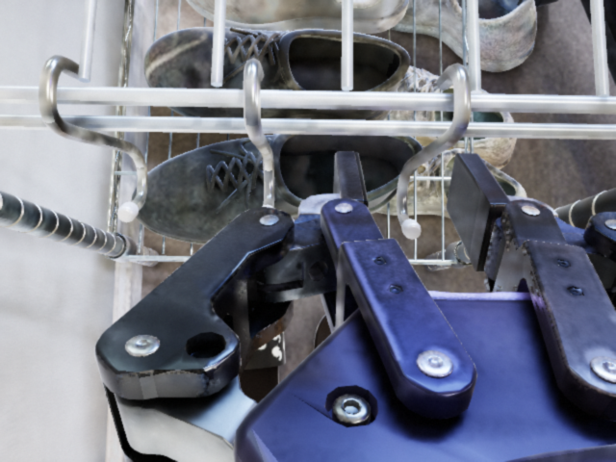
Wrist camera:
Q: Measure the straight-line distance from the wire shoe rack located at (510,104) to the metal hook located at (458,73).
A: Estimated: 1.5 cm.
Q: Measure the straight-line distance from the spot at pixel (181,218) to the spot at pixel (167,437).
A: Estimated: 42.1 cm.
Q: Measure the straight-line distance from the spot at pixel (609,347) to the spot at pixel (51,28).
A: Estimated: 51.5 cm.
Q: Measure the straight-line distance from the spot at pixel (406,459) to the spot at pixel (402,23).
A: Estimated: 73.5 cm.
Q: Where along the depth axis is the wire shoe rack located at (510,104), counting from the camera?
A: Estimated at 11.6 cm.
